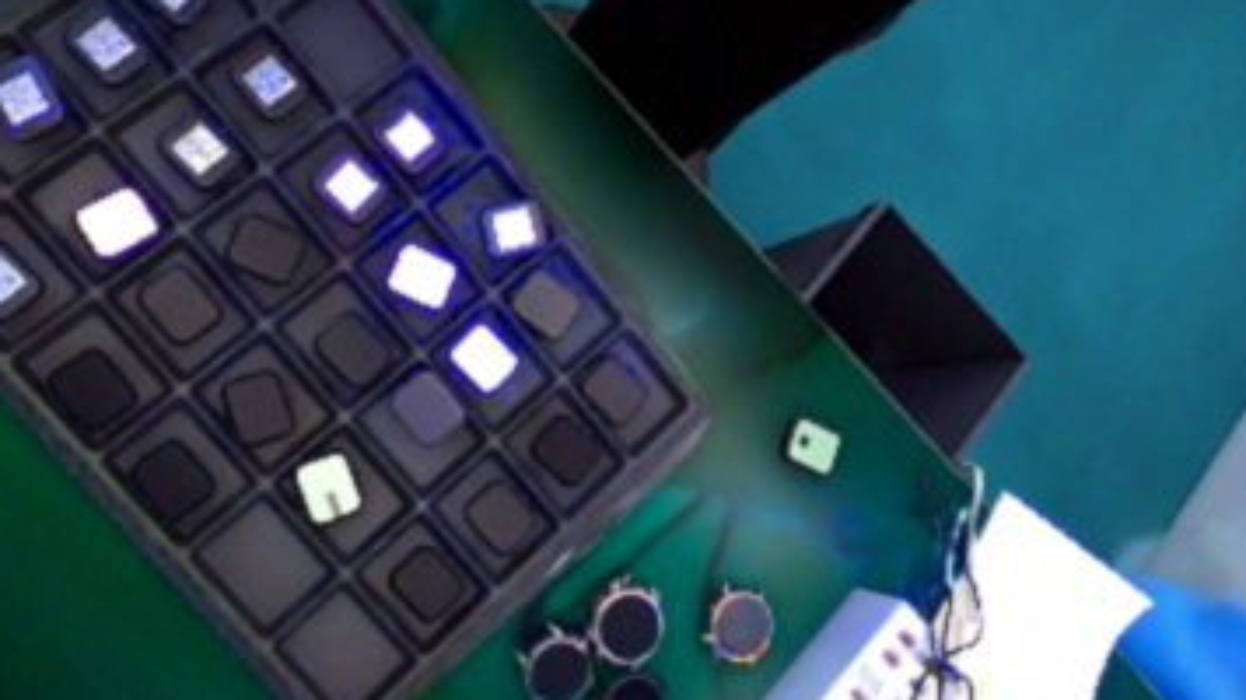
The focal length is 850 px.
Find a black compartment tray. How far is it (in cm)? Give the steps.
Position in the image: (362, 635)
Edges: (52, 453), (468, 87)
Span in pixels = √((468 − 52)² + (453 − 87)²) = 554 px
True span ≈ 34.0 cm
Distance = focal length × true span ÷ span in pixels = 850 × 34.0 ÷ 554 = 52.2 cm
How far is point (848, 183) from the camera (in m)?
1.54
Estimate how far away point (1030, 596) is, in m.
0.67
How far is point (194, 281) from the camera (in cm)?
50.5
